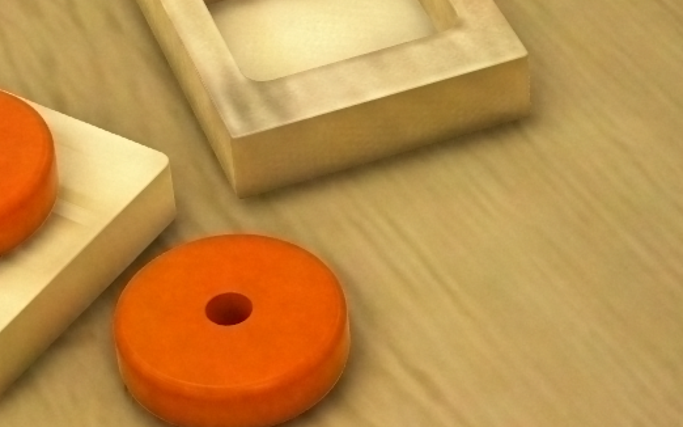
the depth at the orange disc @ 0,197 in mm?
The orange disc @ 0,197 sits 514 mm from the camera.

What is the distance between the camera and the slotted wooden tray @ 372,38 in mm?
The depth at the slotted wooden tray @ 372,38 is 570 mm.

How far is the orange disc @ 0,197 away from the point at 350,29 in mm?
As the crow flies, the orange disc @ 0,197 to the point at 350,29 is 87 mm.

